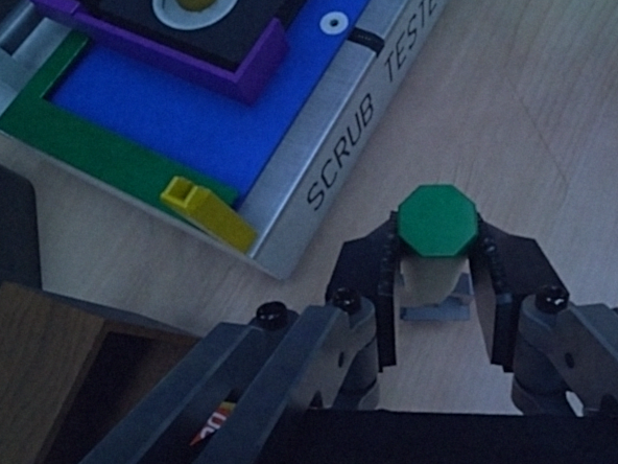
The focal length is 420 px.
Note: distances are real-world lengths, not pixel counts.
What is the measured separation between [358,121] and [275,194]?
0.07m

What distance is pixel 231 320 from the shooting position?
256mm

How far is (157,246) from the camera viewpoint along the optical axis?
0.939 ft

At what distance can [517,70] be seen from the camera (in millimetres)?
263

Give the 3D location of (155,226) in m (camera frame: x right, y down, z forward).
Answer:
(-0.095, -0.003, 0.292)

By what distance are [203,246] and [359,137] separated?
11.9 cm

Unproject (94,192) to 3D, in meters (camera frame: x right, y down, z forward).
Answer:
(-0.139, -0.025, 0.313)

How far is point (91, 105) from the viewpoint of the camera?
25.6 centimetres

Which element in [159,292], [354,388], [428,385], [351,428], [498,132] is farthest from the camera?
[159,292]

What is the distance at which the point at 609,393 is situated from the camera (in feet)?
0.15

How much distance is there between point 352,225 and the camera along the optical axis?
0.26 meters

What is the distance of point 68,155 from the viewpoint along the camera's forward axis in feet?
0.78

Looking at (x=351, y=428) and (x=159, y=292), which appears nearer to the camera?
(x=351, y=428)

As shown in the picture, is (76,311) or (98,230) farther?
(98,230)

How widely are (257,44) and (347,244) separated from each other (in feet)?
0.48

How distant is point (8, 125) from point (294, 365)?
26.4 cm

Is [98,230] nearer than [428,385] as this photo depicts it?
No

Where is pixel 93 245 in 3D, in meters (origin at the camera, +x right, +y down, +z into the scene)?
(-0.134, 0.009, 0.298)

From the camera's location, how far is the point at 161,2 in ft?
0.80

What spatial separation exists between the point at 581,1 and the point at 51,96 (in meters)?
0.34

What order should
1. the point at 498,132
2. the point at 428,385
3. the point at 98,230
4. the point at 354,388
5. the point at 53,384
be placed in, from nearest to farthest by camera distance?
the point at 354,388 → the point at 53,384 → the point at 428,385 → the point at 498,132 → the point at 98,230

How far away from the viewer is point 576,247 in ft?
0.71

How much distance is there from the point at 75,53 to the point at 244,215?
142 mm
